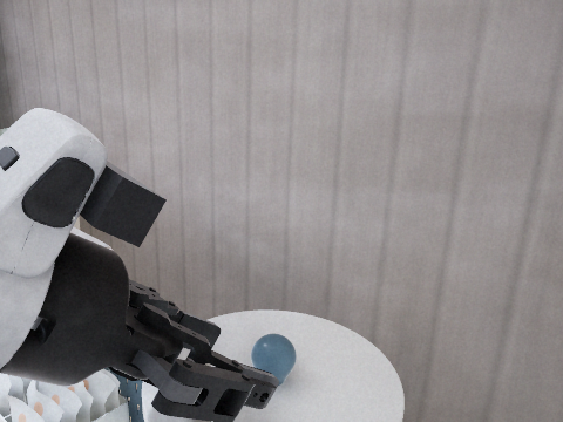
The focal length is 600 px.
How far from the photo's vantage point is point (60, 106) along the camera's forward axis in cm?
107.3

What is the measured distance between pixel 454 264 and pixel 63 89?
763 millimetres

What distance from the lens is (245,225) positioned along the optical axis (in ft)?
2.640

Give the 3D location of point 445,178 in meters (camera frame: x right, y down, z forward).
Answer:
(0.157, -0.031, 0.583)

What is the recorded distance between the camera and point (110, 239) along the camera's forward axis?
1.074 meters

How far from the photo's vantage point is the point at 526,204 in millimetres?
536

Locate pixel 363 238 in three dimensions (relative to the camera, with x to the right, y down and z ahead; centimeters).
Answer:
(9.1, 3.1, 67.2)

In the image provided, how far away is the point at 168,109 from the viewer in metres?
0.854

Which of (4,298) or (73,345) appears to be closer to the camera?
(4,298)

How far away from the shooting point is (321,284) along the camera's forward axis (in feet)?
2.412

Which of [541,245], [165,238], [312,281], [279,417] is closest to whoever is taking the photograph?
[279,417]

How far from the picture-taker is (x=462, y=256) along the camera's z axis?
1.945 ft

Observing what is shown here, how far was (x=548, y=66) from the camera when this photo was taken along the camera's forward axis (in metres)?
0.494

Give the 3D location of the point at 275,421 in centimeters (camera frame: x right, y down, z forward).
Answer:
(-0.4, 13.7, 39.0)

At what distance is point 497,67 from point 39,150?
40.5 centimetres

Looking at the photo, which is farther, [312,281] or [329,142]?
[312,281]

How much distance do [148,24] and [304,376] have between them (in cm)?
59.0

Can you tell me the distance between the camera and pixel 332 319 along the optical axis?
739 millimetres

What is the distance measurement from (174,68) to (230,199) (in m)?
0.198

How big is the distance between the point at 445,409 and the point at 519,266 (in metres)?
0.197

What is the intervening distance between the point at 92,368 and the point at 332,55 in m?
0.447

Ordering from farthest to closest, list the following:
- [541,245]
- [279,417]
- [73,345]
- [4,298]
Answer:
[541,245] → [279,417] → [73,345] → [4,298]
